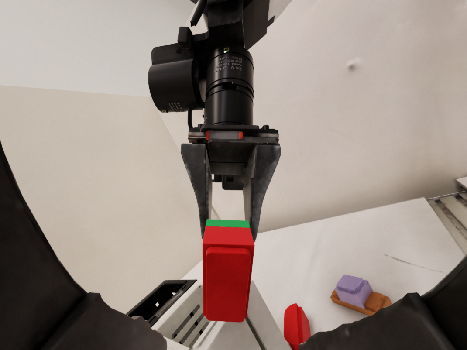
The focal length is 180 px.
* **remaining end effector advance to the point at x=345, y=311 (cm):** 19
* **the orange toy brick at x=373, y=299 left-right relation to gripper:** right
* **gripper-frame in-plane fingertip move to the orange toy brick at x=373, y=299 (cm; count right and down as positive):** (20, 7)
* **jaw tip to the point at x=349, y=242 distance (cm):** 43
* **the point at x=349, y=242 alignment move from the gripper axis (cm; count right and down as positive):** (29, 3)
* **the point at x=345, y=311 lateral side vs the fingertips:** right
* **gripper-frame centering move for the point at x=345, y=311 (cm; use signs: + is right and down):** (18, 9)
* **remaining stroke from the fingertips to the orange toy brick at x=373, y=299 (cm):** 16
